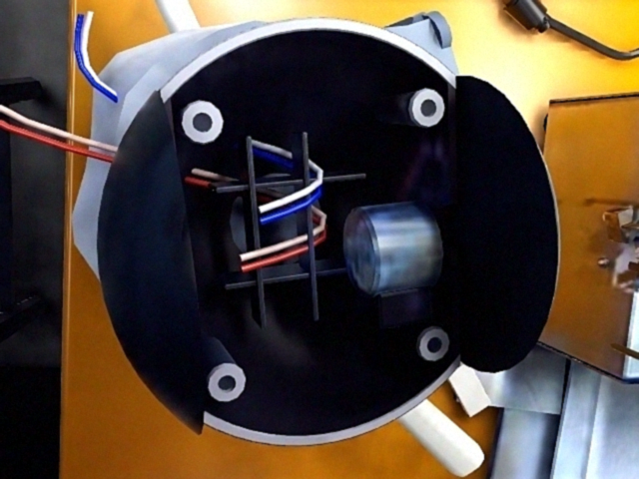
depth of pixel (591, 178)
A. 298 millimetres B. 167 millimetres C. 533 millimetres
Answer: A.
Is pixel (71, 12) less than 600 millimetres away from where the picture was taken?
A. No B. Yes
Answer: B.
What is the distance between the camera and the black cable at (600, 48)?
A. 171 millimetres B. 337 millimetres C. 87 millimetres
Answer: B.
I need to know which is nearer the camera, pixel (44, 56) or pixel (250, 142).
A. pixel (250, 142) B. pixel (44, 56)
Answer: A.
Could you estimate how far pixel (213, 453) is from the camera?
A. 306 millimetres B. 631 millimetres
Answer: A.
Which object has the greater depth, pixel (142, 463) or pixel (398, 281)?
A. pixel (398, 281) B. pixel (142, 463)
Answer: B.
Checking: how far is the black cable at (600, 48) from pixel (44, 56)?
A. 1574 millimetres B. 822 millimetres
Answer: B.
